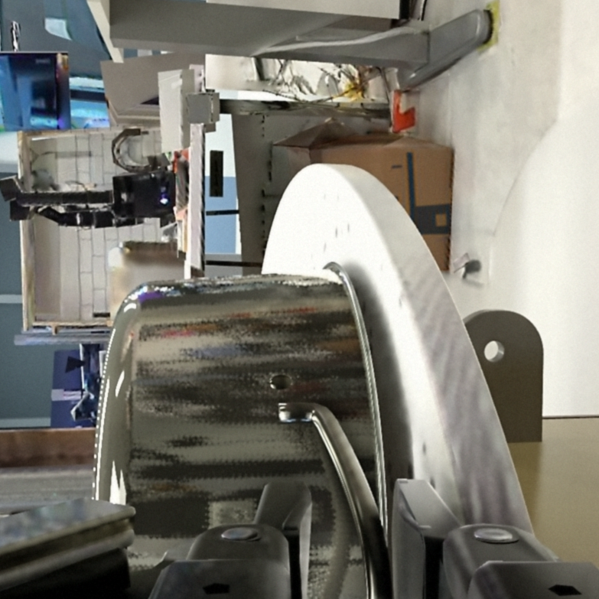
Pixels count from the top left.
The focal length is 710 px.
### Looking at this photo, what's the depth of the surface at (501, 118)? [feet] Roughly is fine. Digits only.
4

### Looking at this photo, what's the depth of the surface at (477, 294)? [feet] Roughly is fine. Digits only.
5

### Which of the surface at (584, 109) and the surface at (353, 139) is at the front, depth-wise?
surface at (584, 109)

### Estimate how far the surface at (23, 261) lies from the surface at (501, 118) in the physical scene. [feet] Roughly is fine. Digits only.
4

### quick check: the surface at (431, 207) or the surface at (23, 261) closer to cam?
surface at (431, 207)

